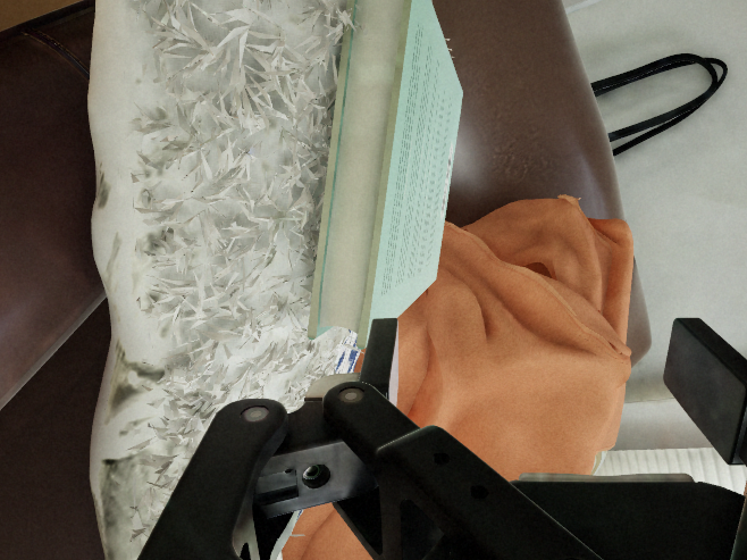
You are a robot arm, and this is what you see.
Question: Horizontal and vertical move so the jaws point at the teal book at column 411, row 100 in centimetres? Just the number. Use signs: + is right and down.
Answer: (-3.7, -6.2)

Question: does the tool need to go right to center on the spot at column 428, row 80
Return a boolean.
Answer: false

Question: how far sideways is the spot at column 234, row 393 from the tool tip
Use centimetres. Just the number. Count right as positive.
Answer: -12.2

Question: whats the distance gripper tips -> the spot at column 490, row 418
Use centimetres. Just the number.
Answer: 37.3

